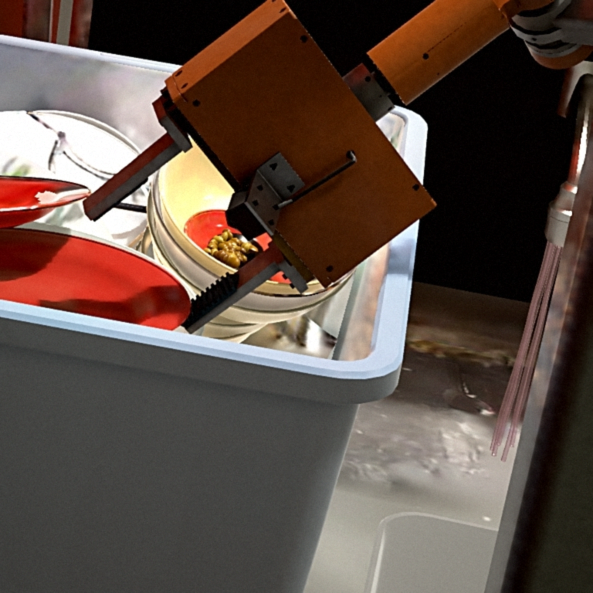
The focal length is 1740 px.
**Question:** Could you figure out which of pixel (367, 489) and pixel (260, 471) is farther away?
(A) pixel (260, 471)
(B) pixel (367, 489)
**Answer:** (B) pixel (367, 489)

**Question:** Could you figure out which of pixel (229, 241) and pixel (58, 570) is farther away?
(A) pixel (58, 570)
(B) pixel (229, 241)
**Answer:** (B) pixel (229, 241)

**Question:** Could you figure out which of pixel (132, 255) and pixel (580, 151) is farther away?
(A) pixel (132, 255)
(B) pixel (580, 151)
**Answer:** (B) pixel (580, 151)

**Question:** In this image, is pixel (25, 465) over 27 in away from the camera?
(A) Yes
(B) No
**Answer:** (A) Yes

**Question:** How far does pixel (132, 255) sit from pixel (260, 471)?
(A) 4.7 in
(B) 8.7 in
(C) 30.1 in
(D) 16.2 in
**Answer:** (B) 8.7 in

